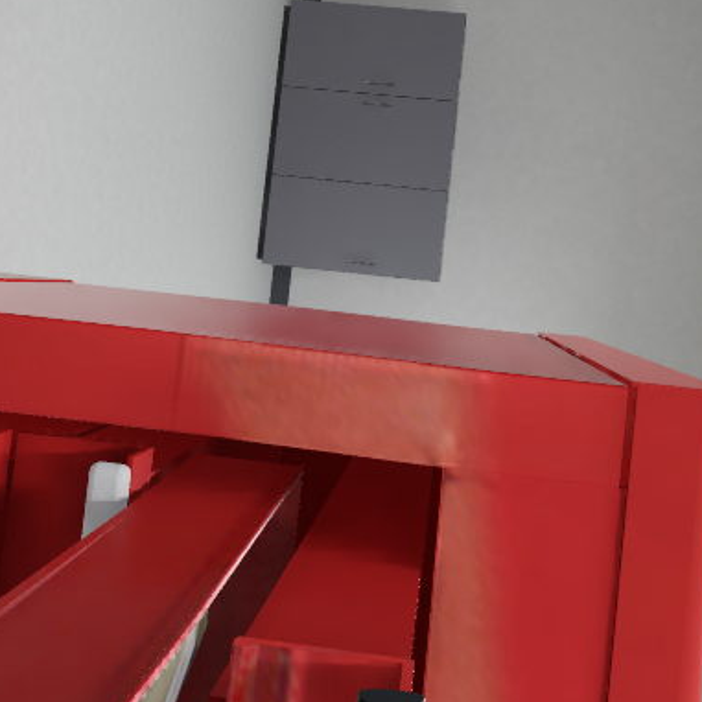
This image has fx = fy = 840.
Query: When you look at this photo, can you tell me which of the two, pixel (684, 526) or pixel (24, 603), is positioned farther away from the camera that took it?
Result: The more distant is pixel (684, 526).
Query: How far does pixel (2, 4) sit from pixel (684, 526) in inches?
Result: My estimate is 72.5 inches.
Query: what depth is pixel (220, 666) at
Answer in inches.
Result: The depth is 11.6 inches.
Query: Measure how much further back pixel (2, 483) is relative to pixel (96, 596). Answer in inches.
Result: My estimate is 3.4 inches.
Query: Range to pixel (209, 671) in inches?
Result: Close to 11.6 inches.
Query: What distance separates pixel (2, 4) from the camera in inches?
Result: 67.0 inches.
